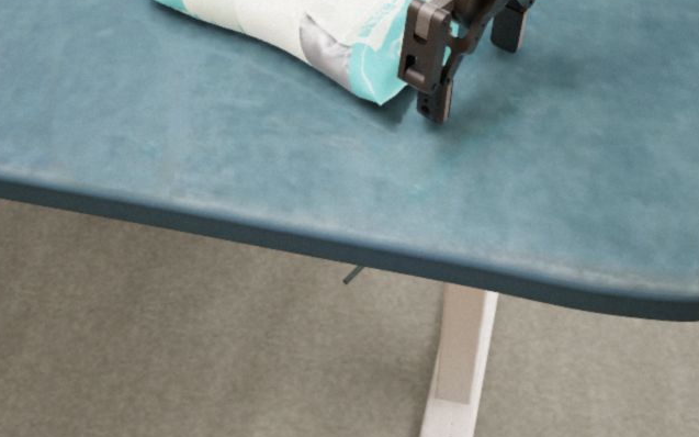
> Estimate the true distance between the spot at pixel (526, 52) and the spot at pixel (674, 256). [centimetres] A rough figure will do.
20 cm.
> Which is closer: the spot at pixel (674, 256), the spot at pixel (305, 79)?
The spot at pixel (674, 256).
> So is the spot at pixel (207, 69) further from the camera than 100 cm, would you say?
Nope.
